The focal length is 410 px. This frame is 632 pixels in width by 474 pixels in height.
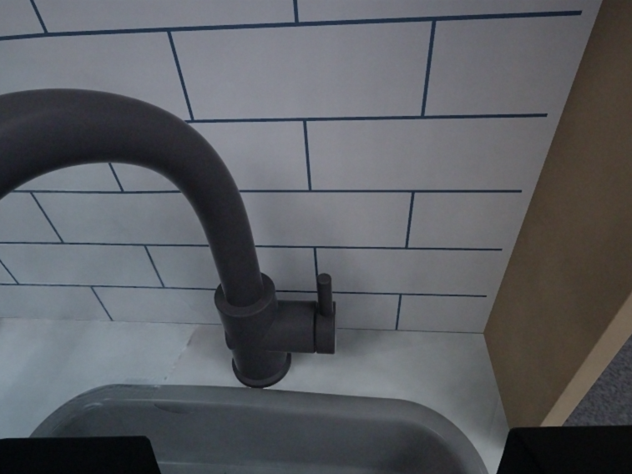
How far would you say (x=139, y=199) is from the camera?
0.211 meters

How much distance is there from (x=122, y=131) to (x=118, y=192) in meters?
0.107

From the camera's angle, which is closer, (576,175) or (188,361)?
(576,175)

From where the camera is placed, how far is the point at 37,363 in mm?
264

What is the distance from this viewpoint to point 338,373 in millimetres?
247

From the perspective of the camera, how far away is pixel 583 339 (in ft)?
0.481

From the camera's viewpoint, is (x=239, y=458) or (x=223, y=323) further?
(x=239, y=458)

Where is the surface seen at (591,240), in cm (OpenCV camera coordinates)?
(9.6, 0.1, 14.3)

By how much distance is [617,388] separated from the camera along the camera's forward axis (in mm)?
884

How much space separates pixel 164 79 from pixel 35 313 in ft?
0.712

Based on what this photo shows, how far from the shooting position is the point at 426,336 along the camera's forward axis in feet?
0.862

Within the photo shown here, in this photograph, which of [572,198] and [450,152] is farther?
[450,152]

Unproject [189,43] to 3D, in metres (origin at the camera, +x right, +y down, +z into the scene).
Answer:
(-0.049, -0.075, 0.158)

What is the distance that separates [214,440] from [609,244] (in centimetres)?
23.7

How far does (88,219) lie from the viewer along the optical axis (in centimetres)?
22.4

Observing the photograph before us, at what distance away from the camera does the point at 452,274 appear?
0.753 ft

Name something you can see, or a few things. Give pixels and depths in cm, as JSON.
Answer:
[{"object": "tap lever", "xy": [326, 324], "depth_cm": 21.3}]

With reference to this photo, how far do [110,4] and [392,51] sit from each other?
0.106 m
